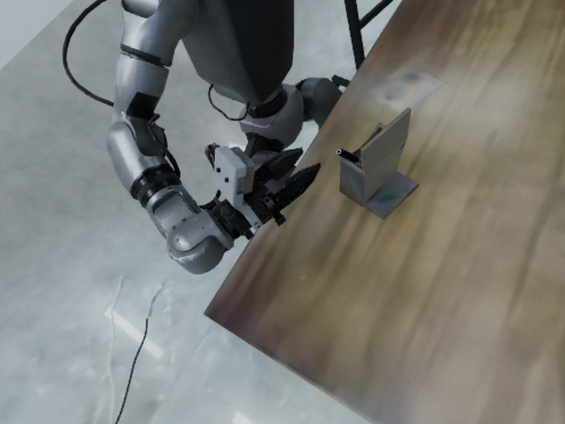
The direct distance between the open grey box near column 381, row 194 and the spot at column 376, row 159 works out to 4.3 inches.
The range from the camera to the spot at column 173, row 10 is 17.3 inches.
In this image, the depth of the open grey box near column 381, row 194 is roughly 22.9 inches.
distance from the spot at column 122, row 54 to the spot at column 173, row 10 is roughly 3.5 inches
